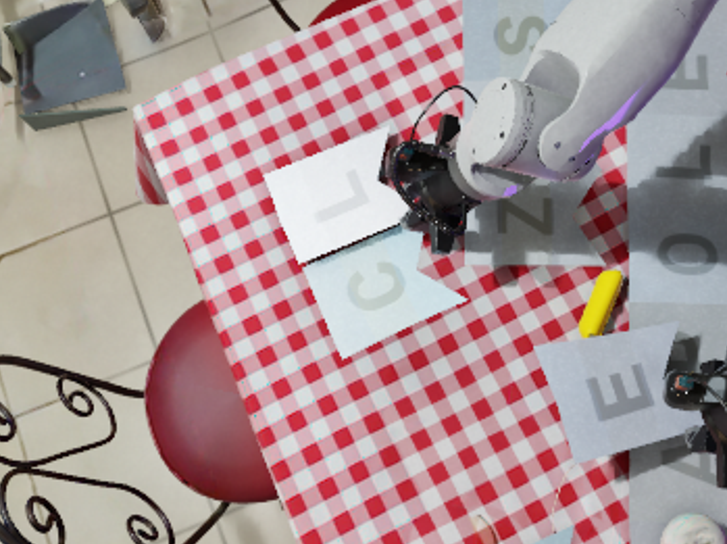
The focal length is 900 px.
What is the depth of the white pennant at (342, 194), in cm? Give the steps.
Physical size ≈ 11.5 cm
Edge pixels: (325, 150), (360, 238)
Apparent size = √((360 - 325)² + (238 - 150)²) = 95 px
Distance = focal length · physical size / apparent size = 900 · 11.5 / 95 = 108.9 cm
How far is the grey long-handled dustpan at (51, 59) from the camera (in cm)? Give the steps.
Physical size ≈ 22.7 cm
Edge pixels: (16, 67), (116, 47)
Apparent size = √((116 - 16)² + (67 - 47)²) = 102 px
Distance = focal length · physical size / apparent size = 900 · 22.7 / 102 = 200.3 cm
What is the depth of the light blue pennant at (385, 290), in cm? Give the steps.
Physical size ≈ 11.2 cm
Edge pixels: (362, 241), (403, 329)
Apparent size = √((403 - 362)² + (329 - 241)²) = 97 px
Distance = focal length · physical size / apparent size = 900 · 11.2 / 97 = 103.9 cm
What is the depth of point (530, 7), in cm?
110.5
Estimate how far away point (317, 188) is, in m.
1.04
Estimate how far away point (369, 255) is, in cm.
103.3
